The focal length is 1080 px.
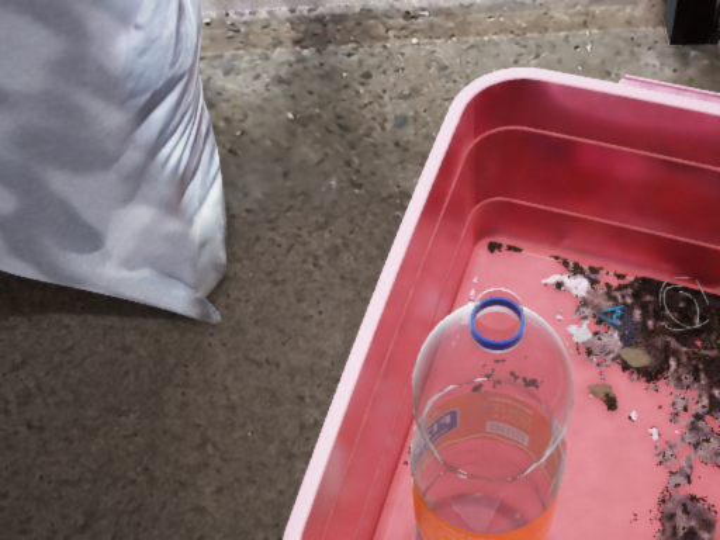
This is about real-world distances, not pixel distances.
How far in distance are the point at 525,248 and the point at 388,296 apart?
0.30 meters

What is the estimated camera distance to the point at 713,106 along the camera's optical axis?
2.794 ft

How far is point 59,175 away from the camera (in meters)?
0.90

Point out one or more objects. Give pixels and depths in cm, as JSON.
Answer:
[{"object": "dry leaf", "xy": [629, 356], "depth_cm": 96.2}, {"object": "clear plastic bottle", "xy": [502, 484], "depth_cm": 67.4}]

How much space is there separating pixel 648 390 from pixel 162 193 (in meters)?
0.46

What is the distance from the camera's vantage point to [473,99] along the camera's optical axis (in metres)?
0.88

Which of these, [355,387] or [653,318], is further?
[653,318]

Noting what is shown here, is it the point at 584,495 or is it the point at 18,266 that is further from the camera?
the point at 18,266

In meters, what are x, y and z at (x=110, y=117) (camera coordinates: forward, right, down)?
(0.868, -0.200, -0.122)

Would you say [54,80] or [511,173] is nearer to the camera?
[54,80]

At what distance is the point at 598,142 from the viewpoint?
2.994 ft

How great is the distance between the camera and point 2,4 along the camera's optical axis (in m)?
0.74

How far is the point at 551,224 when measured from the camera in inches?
39.70

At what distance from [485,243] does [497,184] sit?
0.261 ft

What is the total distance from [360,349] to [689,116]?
1.086ft

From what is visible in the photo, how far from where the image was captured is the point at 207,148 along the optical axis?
108.1cm

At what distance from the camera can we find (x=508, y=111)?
2.997ft

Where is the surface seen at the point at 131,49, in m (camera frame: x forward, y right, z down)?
(0.847, -0.179, -0.172)
